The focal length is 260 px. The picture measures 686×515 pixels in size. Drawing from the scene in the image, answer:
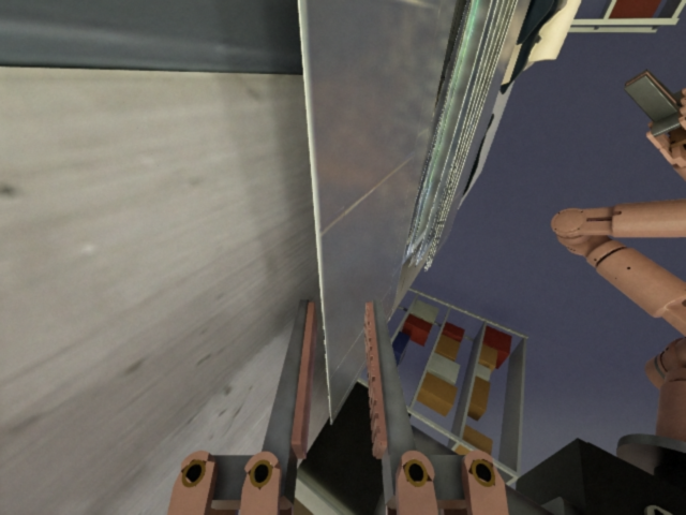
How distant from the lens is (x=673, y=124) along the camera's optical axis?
310mm

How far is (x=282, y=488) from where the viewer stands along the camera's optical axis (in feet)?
0.24

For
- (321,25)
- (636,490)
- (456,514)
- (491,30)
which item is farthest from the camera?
(636,490)

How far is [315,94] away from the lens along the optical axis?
6.7cm

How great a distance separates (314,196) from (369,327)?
0.202 feet

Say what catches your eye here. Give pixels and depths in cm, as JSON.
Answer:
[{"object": "grey sheet", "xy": [390, 42], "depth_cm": 8.9}]

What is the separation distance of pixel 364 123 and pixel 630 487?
1.566 ft

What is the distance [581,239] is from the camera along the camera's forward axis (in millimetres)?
591

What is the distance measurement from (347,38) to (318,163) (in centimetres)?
3.3

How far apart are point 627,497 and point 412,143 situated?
44.3cm

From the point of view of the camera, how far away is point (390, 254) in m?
0.19

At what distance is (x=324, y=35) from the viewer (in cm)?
6.2

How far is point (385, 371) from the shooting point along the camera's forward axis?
98 mm

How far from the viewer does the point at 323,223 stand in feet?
0.30

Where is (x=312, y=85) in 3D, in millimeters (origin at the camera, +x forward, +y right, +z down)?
(65, -8, -42)

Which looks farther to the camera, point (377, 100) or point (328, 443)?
point (328, 443)

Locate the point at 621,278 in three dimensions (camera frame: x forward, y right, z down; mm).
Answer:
(516, 546, 41)

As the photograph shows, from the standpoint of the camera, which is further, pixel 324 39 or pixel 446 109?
pixel 446 109
